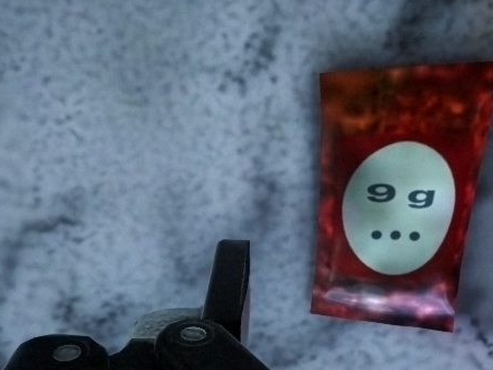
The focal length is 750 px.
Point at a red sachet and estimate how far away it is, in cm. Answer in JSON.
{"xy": [371, 159], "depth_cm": 16.5}
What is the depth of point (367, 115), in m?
0.162
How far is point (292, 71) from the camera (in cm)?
16.4
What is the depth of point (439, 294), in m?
0.179
